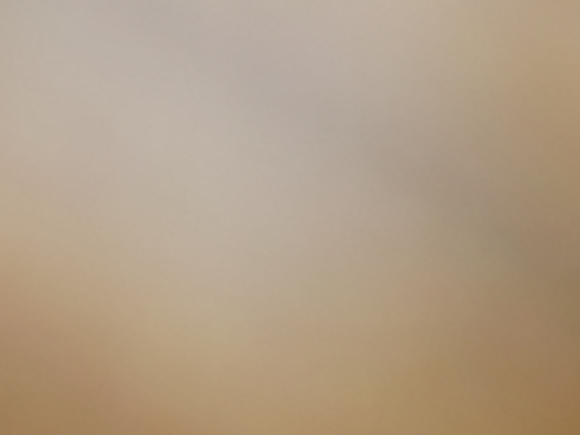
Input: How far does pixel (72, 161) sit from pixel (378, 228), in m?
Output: I get 0.027 m.
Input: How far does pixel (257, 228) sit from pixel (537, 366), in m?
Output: I get 0.026 m.
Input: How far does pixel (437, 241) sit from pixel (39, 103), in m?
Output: I get 0.036 m.
